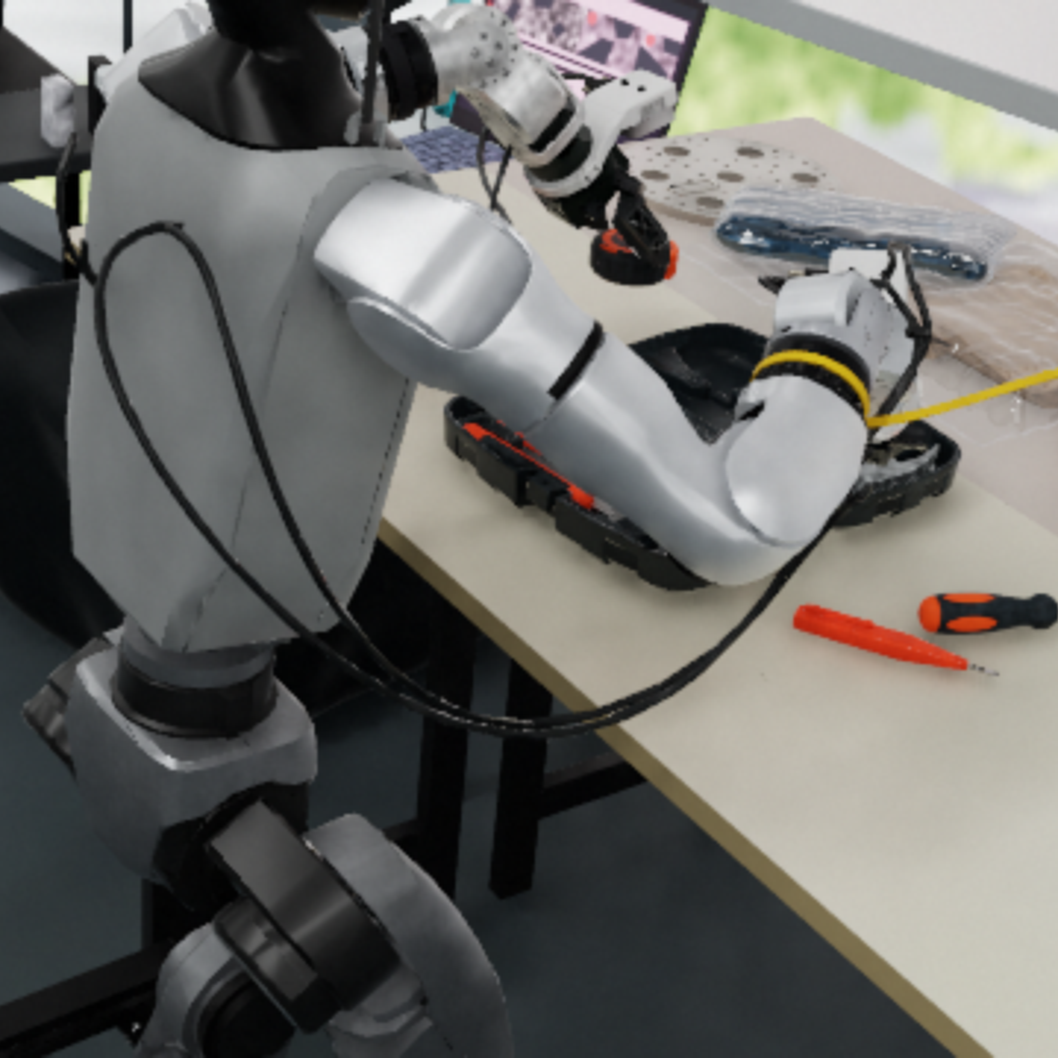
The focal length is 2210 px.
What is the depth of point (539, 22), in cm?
231.5
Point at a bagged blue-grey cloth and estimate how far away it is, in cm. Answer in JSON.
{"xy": [936, 248], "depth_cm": 174.9}
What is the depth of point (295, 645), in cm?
238.2
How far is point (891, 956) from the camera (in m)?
1.083
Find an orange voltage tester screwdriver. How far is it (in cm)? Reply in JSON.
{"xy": [833, 627], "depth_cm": 132.0}
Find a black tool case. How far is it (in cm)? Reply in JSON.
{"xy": [627, 545], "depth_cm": 134.3}
